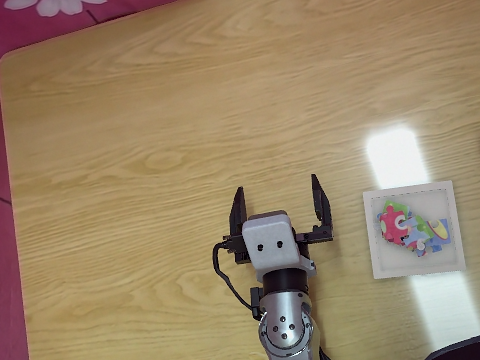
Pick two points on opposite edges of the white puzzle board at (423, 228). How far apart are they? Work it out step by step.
Real span ~ 10.8 cm
Edges: (368, 236), (458, 224)
Span in pixels = sqrt((458 - 368)**2 + (236 - 224)**2) = 91 px
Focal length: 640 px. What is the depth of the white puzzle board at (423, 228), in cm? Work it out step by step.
Depth = focal length * real span / span in pixels = 640 * 10.8 / 91 = 76.0 cm
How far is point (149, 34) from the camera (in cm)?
93.7
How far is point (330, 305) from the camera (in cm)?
80.6
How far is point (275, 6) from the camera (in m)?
0.892
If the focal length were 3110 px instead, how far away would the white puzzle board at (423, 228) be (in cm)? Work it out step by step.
Depth = focal length * real span / span in pixels = 3110 * 10.8 / 91 = 369.1 cm
